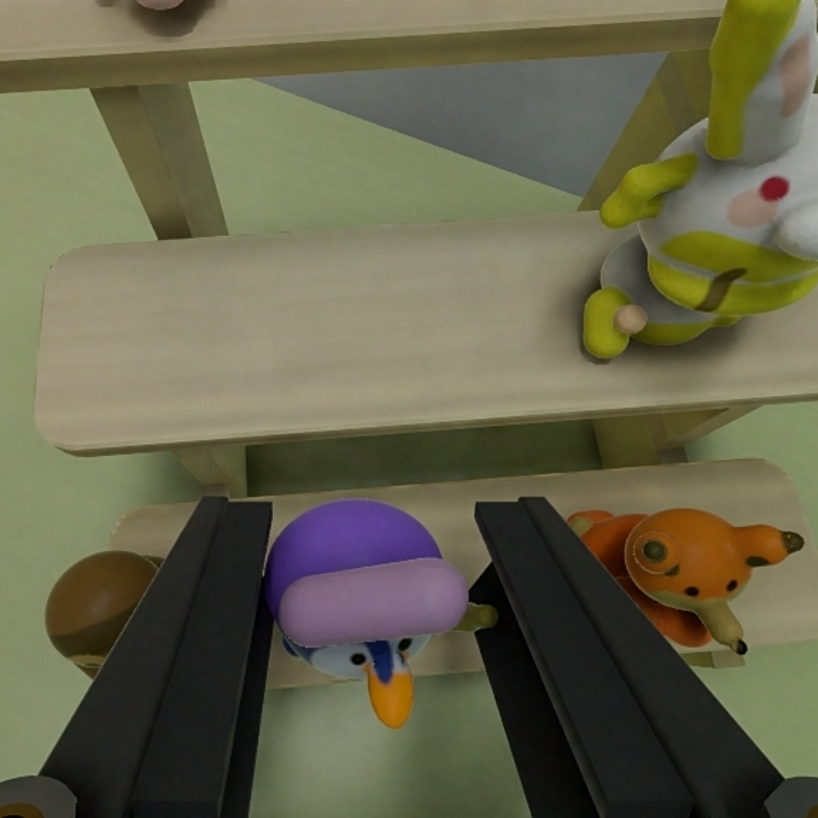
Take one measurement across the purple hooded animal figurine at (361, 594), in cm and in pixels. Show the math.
True size: about 3.0 cm
Edges: (286, 526), (421, 649)
Size in the image = sqrt((421 - 286)^2 + (649 - 526)^2) = 183 px
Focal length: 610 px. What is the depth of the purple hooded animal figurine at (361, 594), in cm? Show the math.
Depth = focal length * true size / size in the image = 610 * 3.0 / 183 = 10.0 cm
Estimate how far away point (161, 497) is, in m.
0.225
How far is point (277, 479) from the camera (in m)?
0.227
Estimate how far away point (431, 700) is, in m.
0.202
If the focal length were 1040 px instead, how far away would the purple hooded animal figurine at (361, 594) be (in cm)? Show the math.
Depth = focal length * true size / size in the image = 1040 * 3.0 / 183 = 17.0 cm
